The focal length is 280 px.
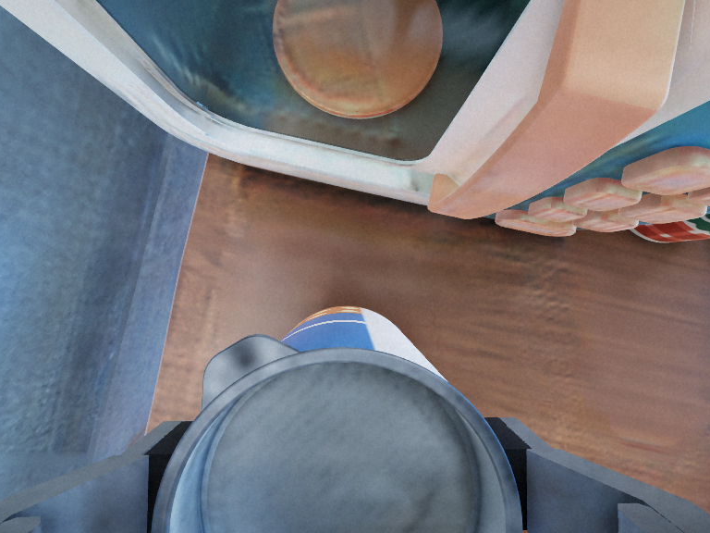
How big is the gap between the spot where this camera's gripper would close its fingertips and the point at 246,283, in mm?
111

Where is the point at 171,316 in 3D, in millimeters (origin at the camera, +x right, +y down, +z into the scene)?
(-105, 28, 165)

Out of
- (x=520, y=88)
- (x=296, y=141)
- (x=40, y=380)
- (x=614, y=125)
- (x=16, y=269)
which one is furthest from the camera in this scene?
(x=40, y=380)

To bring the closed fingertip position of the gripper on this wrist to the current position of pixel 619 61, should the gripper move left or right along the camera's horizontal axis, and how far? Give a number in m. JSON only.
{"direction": "right", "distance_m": 0.042}

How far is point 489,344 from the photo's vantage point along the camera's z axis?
0.17 m

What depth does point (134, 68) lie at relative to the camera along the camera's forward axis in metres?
0.09

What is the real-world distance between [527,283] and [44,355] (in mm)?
305

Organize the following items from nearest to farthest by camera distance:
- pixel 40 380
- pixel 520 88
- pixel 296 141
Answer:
pixel 520 88, pixel 296 141, pixel 40 380

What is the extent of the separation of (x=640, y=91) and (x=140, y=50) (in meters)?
0.13

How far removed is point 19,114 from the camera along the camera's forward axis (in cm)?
15.0

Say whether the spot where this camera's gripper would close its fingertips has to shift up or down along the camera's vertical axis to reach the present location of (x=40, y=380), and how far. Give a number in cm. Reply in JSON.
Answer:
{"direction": "down", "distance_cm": 2.3}

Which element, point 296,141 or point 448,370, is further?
point 448,370

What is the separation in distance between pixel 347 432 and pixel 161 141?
0.27 m

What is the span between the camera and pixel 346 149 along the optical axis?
0.442 ft

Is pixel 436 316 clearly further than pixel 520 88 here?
Yes

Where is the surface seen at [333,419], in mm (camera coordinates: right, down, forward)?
(-5, 33, 62)

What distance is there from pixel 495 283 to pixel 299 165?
130 millimetres

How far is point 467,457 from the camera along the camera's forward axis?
0.06 meters

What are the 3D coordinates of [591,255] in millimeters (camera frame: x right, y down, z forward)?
(142, -6, 169)

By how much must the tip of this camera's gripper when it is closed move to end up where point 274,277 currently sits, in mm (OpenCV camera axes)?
(-44, -44, 85)

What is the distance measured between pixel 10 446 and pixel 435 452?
0.26 metres

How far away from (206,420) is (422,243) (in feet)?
0.46

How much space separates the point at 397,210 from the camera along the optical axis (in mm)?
168

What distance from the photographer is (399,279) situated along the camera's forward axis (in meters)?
0.17

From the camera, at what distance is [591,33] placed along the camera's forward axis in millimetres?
42

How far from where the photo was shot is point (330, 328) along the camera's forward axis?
0.07 m
